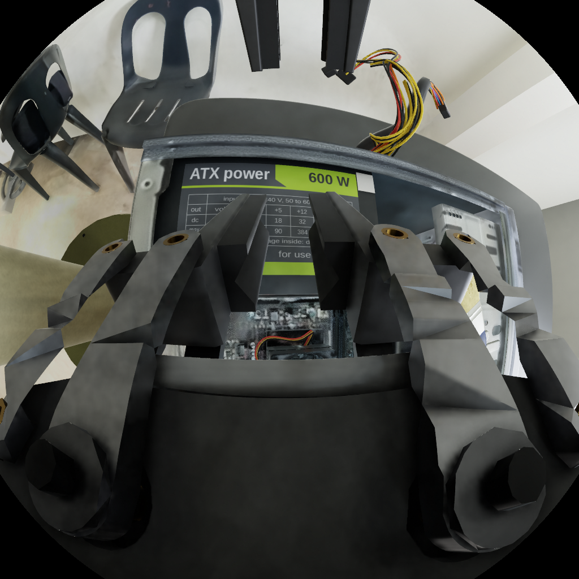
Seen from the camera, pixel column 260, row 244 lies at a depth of 9.2 centimetres.
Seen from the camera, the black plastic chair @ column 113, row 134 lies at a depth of 52.7 centimetres.
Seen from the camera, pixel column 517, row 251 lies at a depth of 16.7 centimetres.
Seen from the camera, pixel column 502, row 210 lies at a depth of 16.9 centimetres.
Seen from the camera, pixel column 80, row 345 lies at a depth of 54.7 centimetres.
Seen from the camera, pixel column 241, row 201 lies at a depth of 8.8 centimetres.
